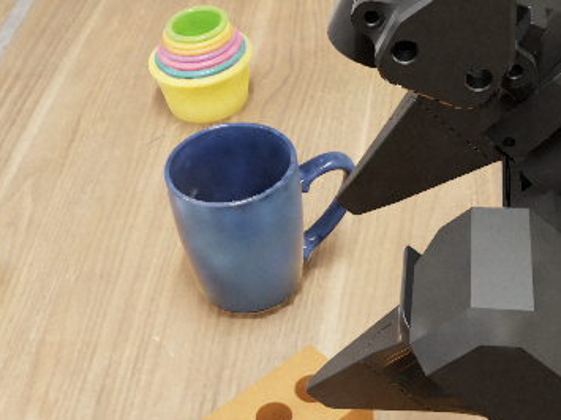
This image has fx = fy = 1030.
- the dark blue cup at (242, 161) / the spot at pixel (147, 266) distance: 0.11 meters
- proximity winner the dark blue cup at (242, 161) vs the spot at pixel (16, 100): the dark blue cup at (242, 161)
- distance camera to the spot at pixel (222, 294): 0.67 meters
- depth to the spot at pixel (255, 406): 0.58 meters
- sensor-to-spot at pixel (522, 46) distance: 0.25 meters
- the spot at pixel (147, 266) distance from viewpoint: 0.73 meters
